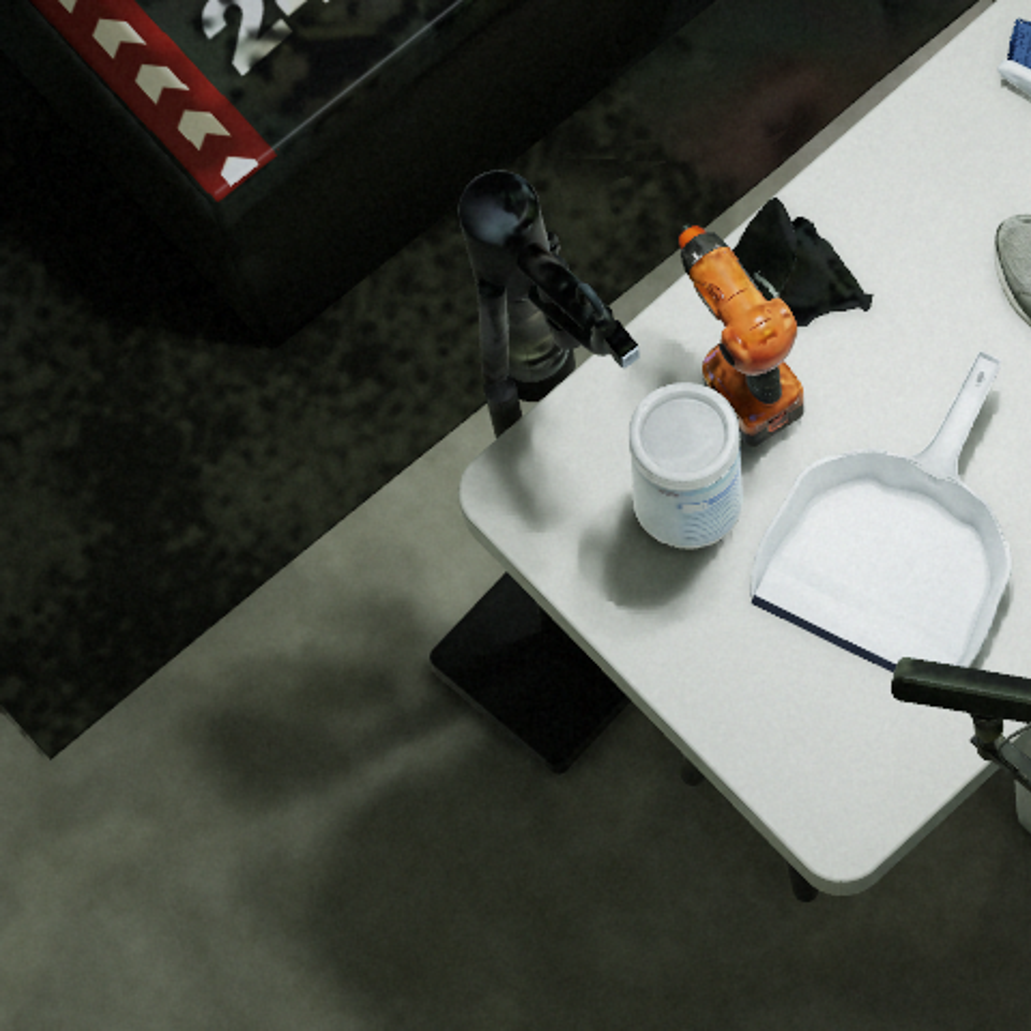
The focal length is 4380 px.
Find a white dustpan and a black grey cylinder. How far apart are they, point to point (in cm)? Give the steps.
White dustpan: at (937, 555), depth ≈ 449.6 cm
Black grey cylinder: at (563, 314), depth ≈ 434.1 cm
Gap in the image plane ≈ 44.9 cm
Depth gap = 449.6 - 434.1 = 15.5 cm
Distance = √(gap in the image plane² + depth gap²) = √(44.9² + 15.5²) = 47.5 cm
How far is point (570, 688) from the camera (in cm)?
531.6
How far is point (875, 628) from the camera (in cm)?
446.8
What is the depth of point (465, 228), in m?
4.316
